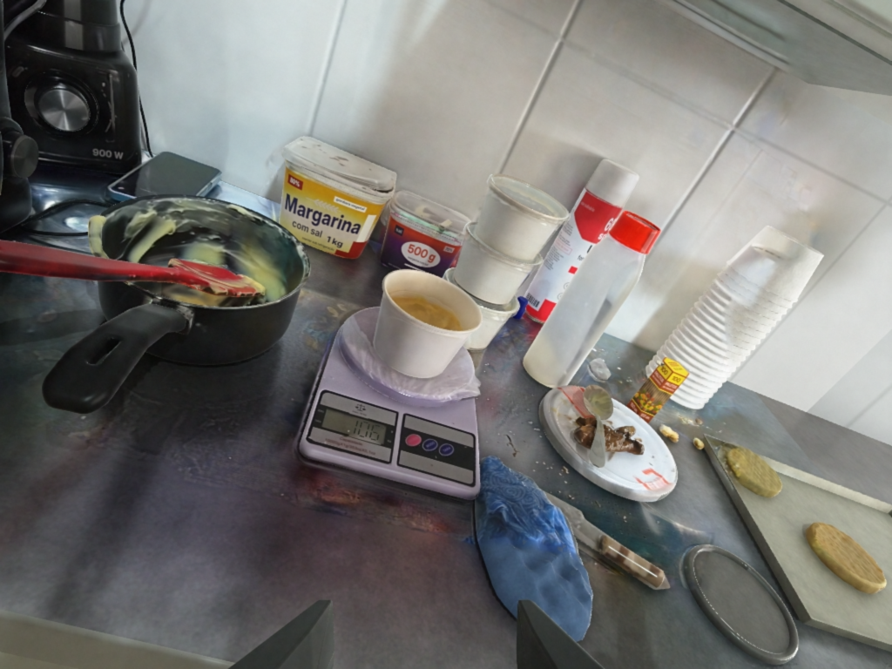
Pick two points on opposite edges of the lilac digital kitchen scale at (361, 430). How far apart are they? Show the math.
Actual size: about 15.1 cm
Endpoints: (322, 377), (476, 417)
Size in the image = sqrt((476 - 322)^2 + (417 - 377)^2) = 159 px
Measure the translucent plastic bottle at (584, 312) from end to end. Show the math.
Actual size: about 19.3 cm
Endpoints: (541, 383), (625, 246)
Size in the image = sqrt((625 - 541)^2 + (383 - 246)^2) = 161 px
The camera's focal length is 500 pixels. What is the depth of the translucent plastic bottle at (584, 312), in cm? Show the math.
Depth = focal length * actual size / size in the image = 500 * 19.3 / 161 = 59.9 cm
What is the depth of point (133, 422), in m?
0.364
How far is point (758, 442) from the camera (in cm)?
75.6
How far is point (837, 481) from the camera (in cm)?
75.5
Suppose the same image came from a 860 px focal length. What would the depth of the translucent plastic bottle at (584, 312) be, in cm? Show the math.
Depth = focal length * actual size / size in the image = 860 * 19.3 / 161 = 103.1 cm
